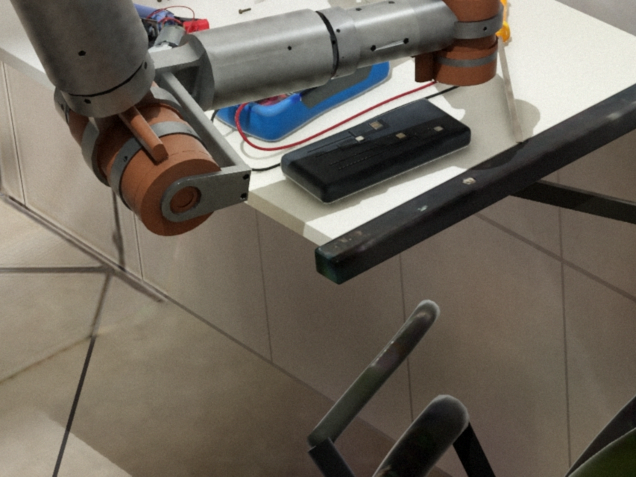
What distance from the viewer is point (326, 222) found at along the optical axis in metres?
2.256

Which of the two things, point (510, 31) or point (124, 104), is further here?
point (510, 31)

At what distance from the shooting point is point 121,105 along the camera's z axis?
6.465ft

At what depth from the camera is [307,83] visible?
2.137 meters

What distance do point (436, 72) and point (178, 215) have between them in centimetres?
30.6

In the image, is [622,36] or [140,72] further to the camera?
[622,36]

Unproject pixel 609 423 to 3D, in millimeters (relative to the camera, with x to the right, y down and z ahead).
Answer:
(230, 146, 2311)

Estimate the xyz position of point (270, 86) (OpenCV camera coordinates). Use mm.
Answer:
(-35, -110, 2118)

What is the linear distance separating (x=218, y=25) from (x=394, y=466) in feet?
1.702

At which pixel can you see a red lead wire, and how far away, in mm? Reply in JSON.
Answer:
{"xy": [419, 88], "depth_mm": 2415}

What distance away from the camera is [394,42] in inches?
85.27

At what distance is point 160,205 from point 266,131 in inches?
14.94

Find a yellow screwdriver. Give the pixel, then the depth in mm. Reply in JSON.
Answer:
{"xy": [505, 33], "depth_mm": 2460}

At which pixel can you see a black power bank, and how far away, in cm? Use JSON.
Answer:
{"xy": [396, 145], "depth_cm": 231.0}

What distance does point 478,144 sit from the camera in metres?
2.338

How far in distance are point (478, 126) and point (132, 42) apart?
0.490m

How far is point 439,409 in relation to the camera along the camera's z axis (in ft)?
7.379

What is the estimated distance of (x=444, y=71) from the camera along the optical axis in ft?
7.255

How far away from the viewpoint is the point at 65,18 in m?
1.897

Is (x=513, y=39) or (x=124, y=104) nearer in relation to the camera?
(x=124, y=104)
